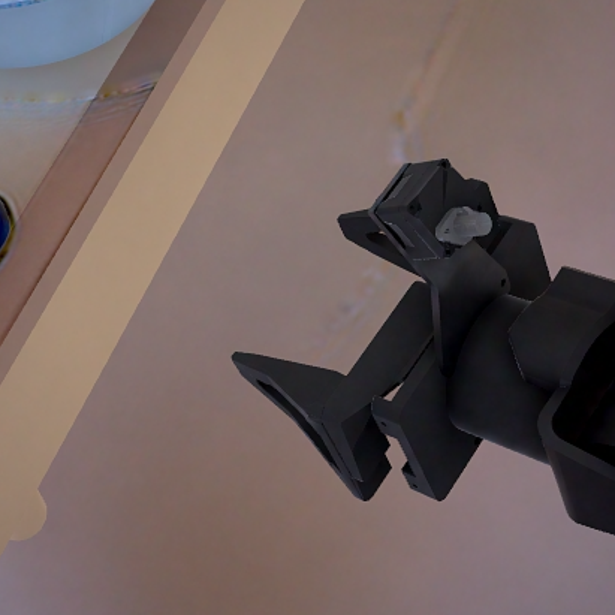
Q: What is the distance between the camera and the surface at [585, 337]? In m, please. A rough figure will do.
A: about 0.44 m
Q: camera to the surface at [478, 187] distance pls
In m, please. A rough figure will do.
A: about 0.51 m
Q: what is distance of the surface at [412, 214] to the camera
In m, please. A rough figure will do.
A: about 0.41 m
Q: Find the depth of the surface at [410, 172]. In m, please. A rough figure will do.
A: about 0.43 m
Q: If I'm looking through this camera, how far away is the surface at [425, 475]? In m, please. A rough figure will do.
A: about 0.48 m
Q: Has the surface at [268, 365] got more than 0.7 m of space between it and the camera? Yes or no?
A: no
Q: What is the depth value of the surface at [499, 344]? In m, please. A rough figure will do.
A: about 0.46 m
